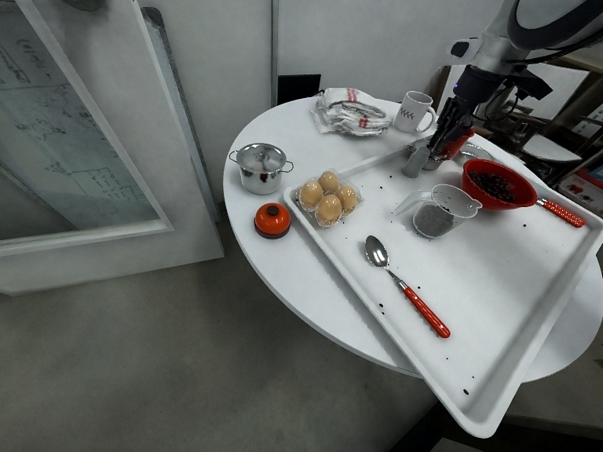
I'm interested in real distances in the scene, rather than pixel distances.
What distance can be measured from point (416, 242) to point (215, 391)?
0.907 m

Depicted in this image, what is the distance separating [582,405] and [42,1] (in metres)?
2.107

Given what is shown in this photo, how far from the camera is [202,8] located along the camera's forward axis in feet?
2.061

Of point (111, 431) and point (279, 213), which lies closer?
point (279, 213)

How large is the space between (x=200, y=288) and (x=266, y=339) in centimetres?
40.3

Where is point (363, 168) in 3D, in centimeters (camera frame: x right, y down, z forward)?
(15.4, -14.5, 52.6)

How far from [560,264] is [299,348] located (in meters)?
0.863

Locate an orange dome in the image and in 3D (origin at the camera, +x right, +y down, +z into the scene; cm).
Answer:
[273,224], at (-4.9, -0.3, 37.2)

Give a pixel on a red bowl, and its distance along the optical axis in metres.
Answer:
(519, 189), 0.511 metres

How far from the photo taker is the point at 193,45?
0.680 m

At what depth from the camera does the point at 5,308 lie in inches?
34.75

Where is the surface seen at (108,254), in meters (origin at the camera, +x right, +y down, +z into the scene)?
(-0.791, 0.118, 0.861)

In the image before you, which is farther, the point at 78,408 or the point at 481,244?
the point at 78,408

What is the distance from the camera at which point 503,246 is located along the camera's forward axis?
0.446 meters

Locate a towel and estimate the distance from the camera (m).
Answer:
(352, 98), 0.604 m

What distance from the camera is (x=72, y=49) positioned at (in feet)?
1.294

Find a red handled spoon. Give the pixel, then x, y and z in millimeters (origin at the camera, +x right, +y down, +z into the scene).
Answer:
(372, 245), at (132, 36, 390)

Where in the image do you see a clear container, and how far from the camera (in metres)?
(438, 209), 0.376 metres

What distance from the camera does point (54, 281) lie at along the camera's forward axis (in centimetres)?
89.8

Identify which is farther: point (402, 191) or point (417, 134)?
point (417, 134)

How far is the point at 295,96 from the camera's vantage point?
943mm

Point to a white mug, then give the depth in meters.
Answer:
[407,120], 0.664 meters

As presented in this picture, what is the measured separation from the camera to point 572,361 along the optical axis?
0.329 meters
